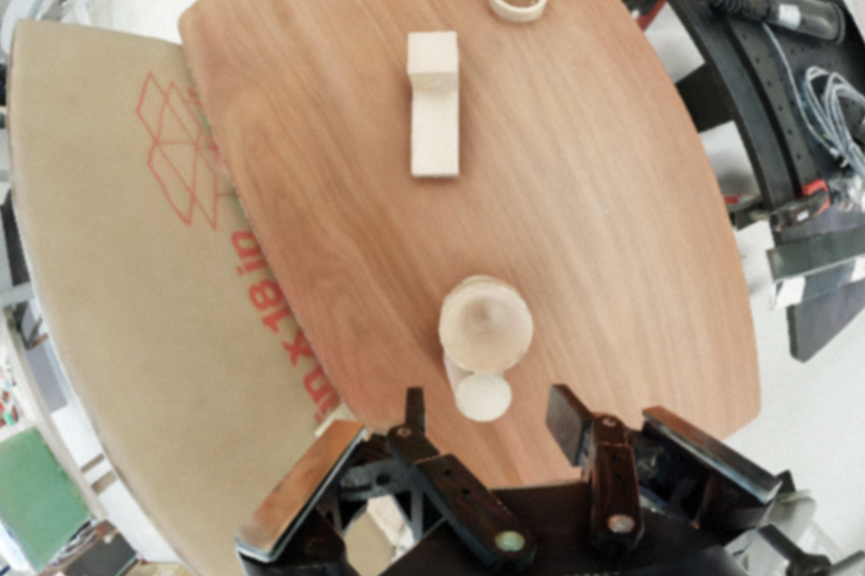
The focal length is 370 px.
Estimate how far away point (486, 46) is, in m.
0.213
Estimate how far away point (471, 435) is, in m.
0.274
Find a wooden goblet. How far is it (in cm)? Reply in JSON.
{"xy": [473, 308], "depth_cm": 20.6}
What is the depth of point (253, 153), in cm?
24.5
